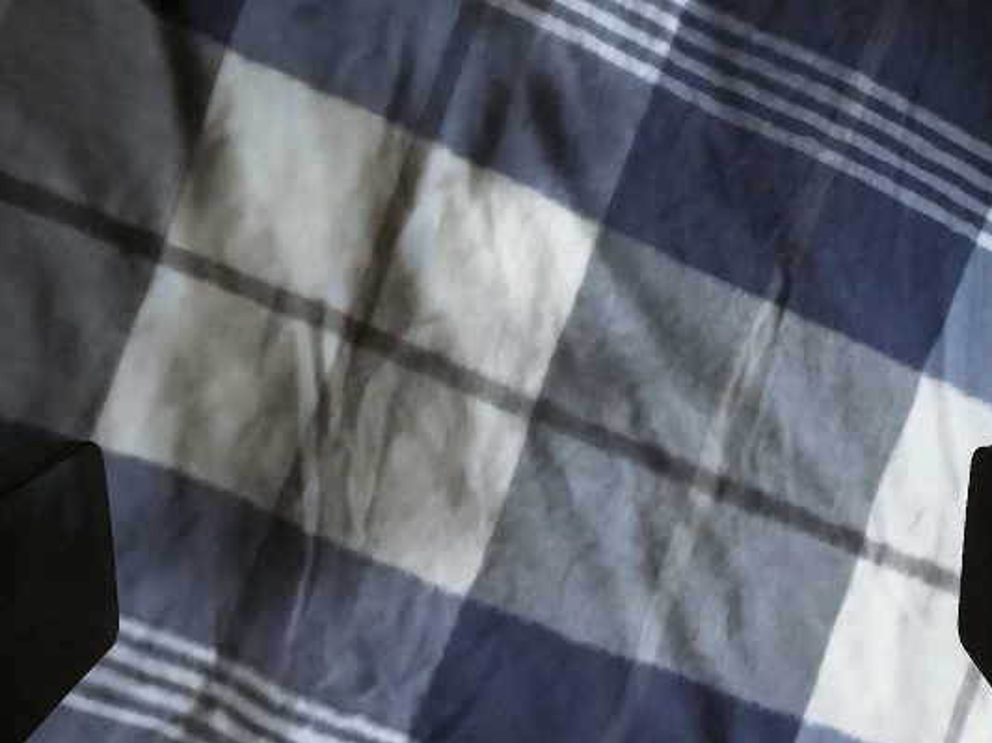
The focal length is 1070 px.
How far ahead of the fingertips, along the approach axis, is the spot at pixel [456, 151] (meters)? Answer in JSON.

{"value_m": 0.310}

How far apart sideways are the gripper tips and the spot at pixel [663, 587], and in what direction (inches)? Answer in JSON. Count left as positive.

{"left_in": -1.3}

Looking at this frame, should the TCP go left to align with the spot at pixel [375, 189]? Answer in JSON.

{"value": true}

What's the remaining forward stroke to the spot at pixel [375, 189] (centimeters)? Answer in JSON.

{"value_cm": 30.4}

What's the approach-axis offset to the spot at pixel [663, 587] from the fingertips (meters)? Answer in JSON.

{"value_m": 0.296}

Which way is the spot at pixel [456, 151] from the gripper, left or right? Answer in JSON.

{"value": "left"}

